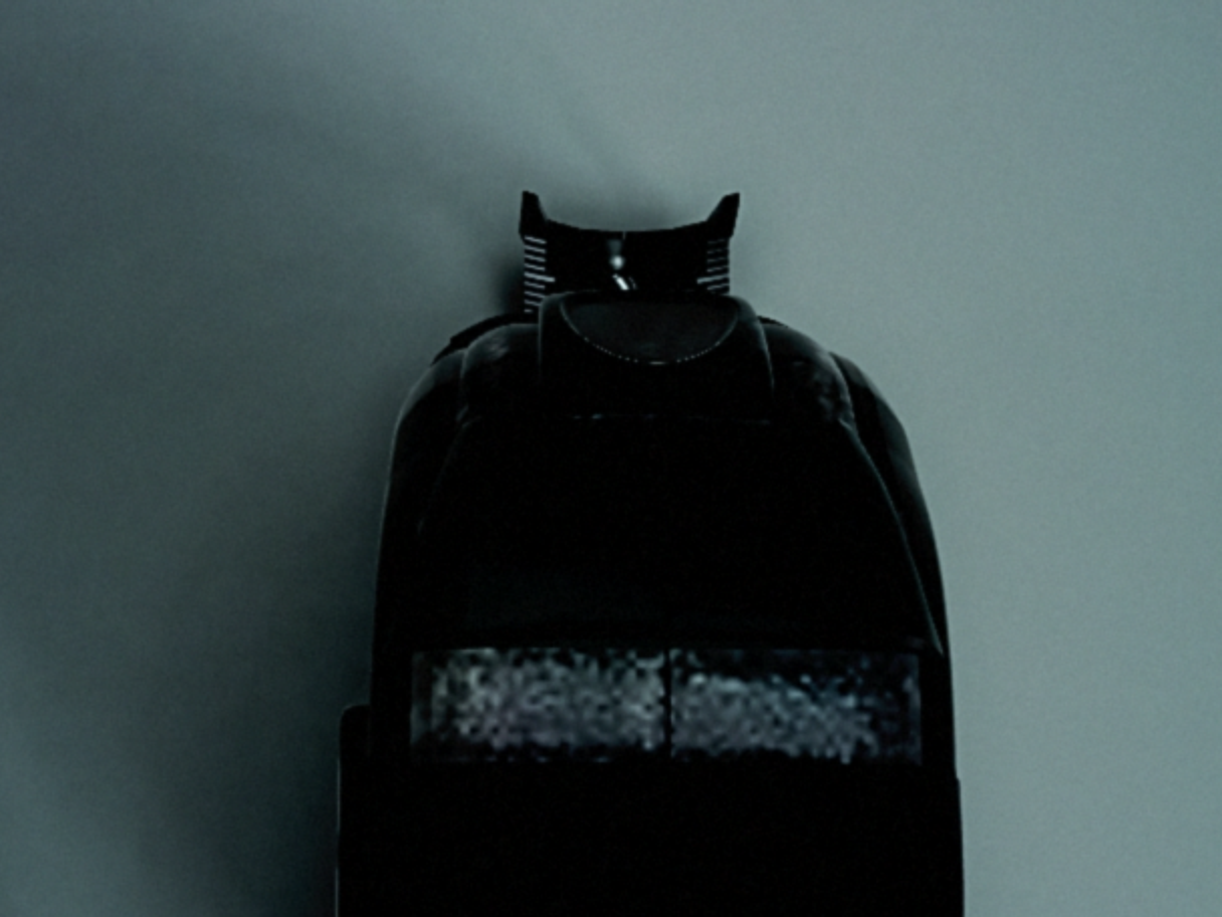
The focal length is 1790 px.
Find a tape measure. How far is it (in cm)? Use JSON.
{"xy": [618, 527], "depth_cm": 12.2}
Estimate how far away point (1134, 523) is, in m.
0.204
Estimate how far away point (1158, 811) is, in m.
0.200
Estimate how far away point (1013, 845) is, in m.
0.200
